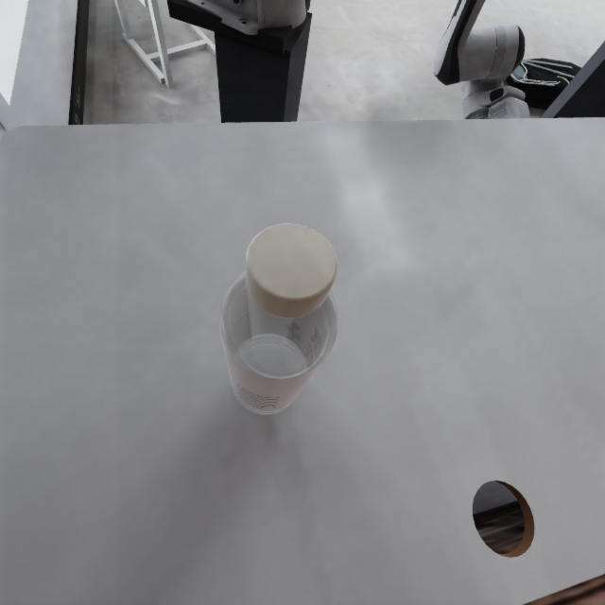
The direct distance between the white chair at 167,79 and the plastic bottle at 270,371 works out to 71.5 inches.
The distance from the camera to the plastic bottle at 270,371 comes out to 7.0 inches.
Along the camera's viewing axis, the white chair at 167,79 is 60.8 inches out.
From the look of it, the point at 400,582 is 11.4 inches from the camera.
The additional distance from the camera to the point at 466,71, beyond the point at 384,576, is 18.5 inches.
As for the point at 558,259 and the point at 110,60, the farther away is the point at 110,60.
Seen from the camera, the point at 180,424 lies at a depth of 12.4 inches.
The real-world distance between the point at 180,424 and the point at 400,582 is approximately 9.2 inches.
